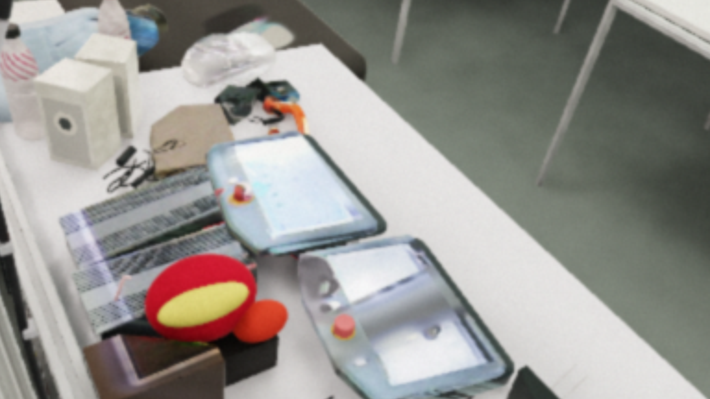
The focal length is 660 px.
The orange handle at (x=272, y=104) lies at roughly 144.2 cm from the camera.
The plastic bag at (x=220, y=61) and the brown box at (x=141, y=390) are 97.7 cm apart.
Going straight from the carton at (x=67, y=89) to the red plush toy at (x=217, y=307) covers 54.9 cm.
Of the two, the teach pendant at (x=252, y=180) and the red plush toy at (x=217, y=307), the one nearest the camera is the red plush toy.
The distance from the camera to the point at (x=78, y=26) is 143.6 cm.
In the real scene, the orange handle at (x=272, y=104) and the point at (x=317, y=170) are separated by 35.6 cm, point to point.
